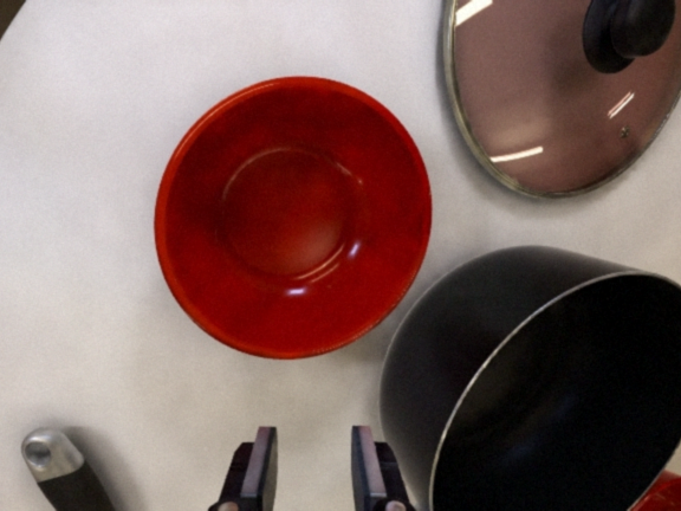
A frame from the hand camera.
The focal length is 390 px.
Camera distance of the black cooking utensil seen at 82,484 in mm?
Estimated at 246 millimeters.
Let me know the depth of the surface at 193,400. In mm, please.
Its depth is about 284 millimeters.
Does the surface at 357,383 lie farther from the camera than the surface at 276,226? Return a boolean.
True
